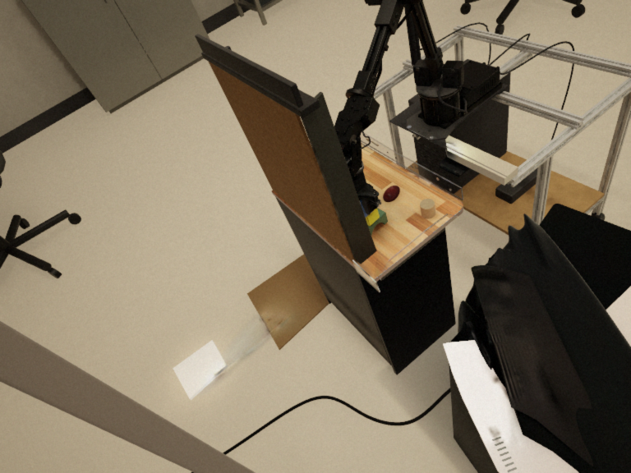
- Give me the direct distance from pixel (387,160) to the black jacket at (557,319).
(A) 24 cm (B) 35 cm (C) 51 cm
- C
- Give me the direct distance from pixel (532,284) to pixel (278,126).
(A) 50 cm (B) 11 cm (C) 23 cm
- A
- Give me the direct distance from pixel (558,52) to pixel (566,385).
(A) 157 cm (B) 86 cm
- B
- Give me the direct distance from pixel (585,262) to pixel (367,330).
(A) 15 cm (B) 23 cm (C) 36 cm (D) 57 cm
- D
